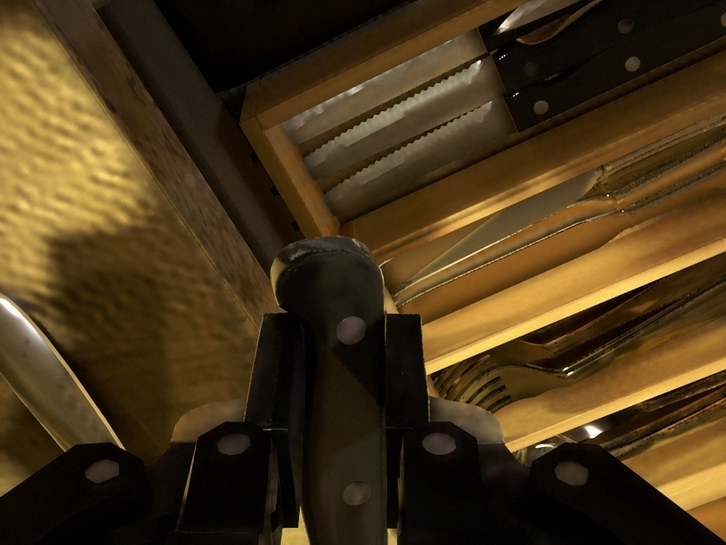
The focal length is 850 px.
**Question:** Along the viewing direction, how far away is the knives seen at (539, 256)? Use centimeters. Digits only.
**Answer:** 37.0

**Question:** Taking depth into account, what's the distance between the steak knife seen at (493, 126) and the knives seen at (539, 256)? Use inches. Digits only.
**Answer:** 2.4

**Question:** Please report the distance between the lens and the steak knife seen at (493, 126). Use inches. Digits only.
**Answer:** 13.8

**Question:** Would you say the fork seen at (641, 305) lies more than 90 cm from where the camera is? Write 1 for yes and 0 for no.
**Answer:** 0

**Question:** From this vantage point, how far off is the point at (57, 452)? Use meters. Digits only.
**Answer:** 0.248

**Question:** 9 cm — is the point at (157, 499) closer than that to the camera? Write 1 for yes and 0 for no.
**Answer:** 0

